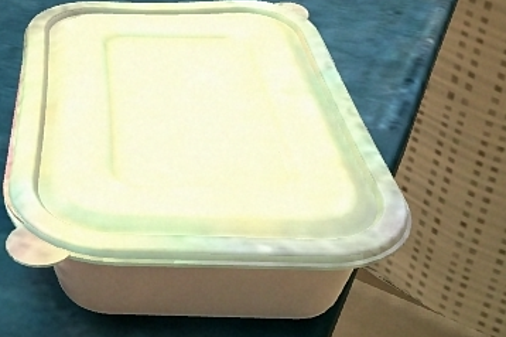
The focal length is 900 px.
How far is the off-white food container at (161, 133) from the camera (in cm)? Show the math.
Actual span ~ 13.8 cm
Endpoints: (14, 132), (370, 136)
Span in pixels = sqrt((370 - 14)**2 + (136 - 132)**2) = 356 px
Distance from the camera = focal length * actual span / span in pixels = 900 * 13.8 / 356 = 34.9 cm
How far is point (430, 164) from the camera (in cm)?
126.6
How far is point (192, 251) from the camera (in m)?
0.289
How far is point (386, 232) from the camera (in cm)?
30.4
